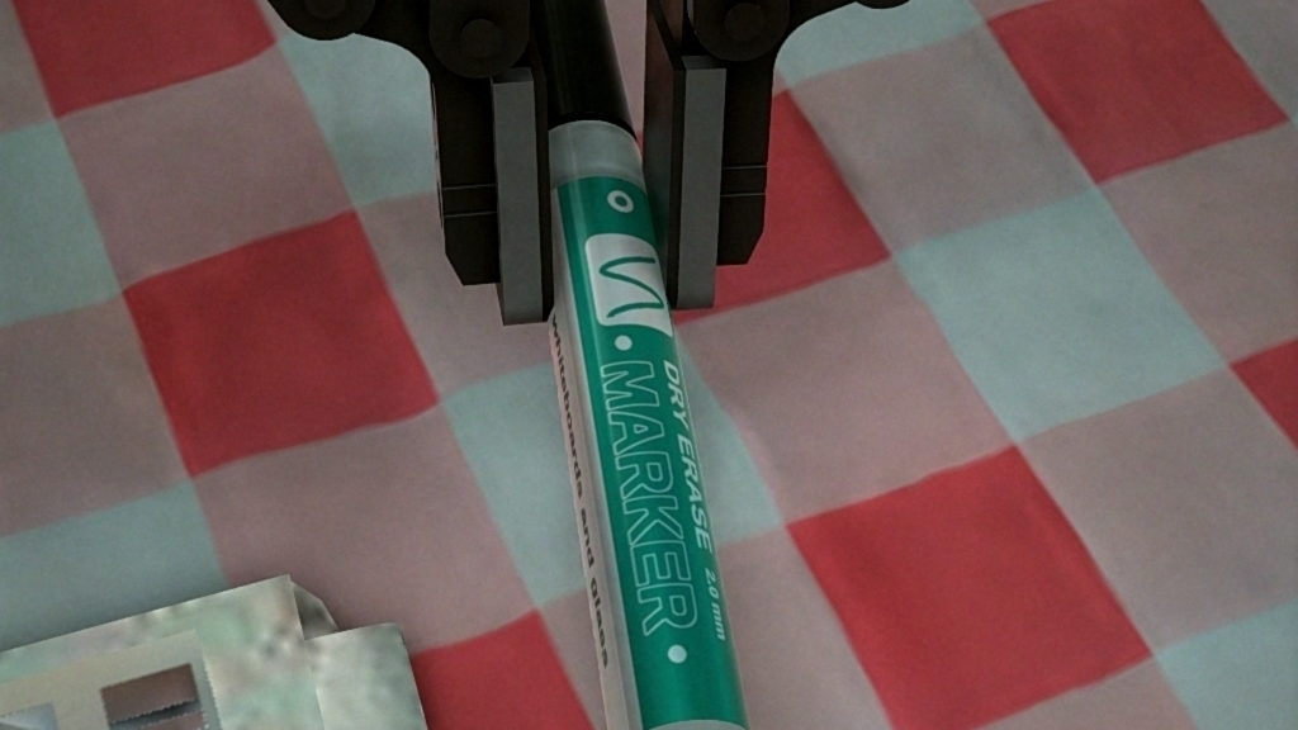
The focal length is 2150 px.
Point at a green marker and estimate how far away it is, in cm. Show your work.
Position in the image: (676, 576)
Opposite edges: (565, 444), (691, 420)
Size in the image = sqrt((691 - 565)^2 + (444 - 420)^2) = 128 px
Actual size ≈ 1.6 cm
Depth = focal length * actual size / size in the image = 2150 * 1.6 / 128 = 26.9 cm
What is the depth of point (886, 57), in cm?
38.6
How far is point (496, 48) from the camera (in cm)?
25.8
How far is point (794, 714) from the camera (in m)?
0.310
